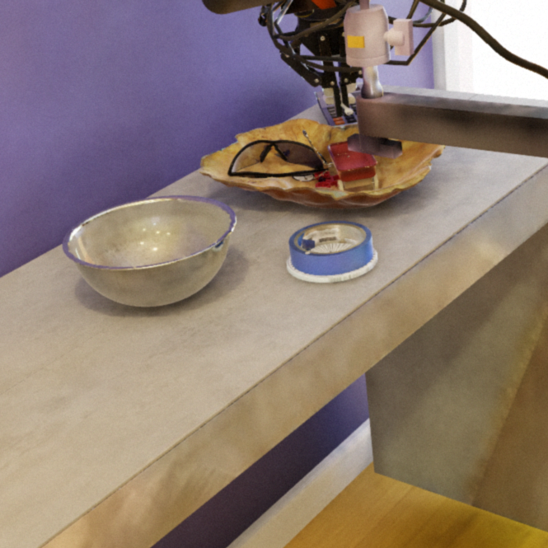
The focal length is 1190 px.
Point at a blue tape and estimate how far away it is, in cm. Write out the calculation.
Pixel: (325, 260)
Edges: (290, 252), (372, 243)
Size in the image = sqrt((372 - 290)**2 + (252 - 243)**2) = 82 px
True size ~ 9.2 cm
Distance from the camera = focal length * true size / size in the image = 1190 * 9.2 / 82 = 133.5 cm
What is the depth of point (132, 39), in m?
1.60
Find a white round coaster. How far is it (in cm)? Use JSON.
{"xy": [374, 260], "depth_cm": 134.5}
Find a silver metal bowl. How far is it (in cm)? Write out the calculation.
Pixel: (181, 236)
Edges: (75, 266), (229, 238)
Size in the image = sqrt((229 - 75)**2 + (266 - 238)**2) = 157 px
True size ~ 17.2 cm
Distance from the camera = focal length * true size / size in the image = 1190 * 17.2 / 157 = 130.4 cm
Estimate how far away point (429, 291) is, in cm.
138.2
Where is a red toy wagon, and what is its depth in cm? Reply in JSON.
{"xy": [358, 170], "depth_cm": 147.7}
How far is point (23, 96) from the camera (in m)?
1.47
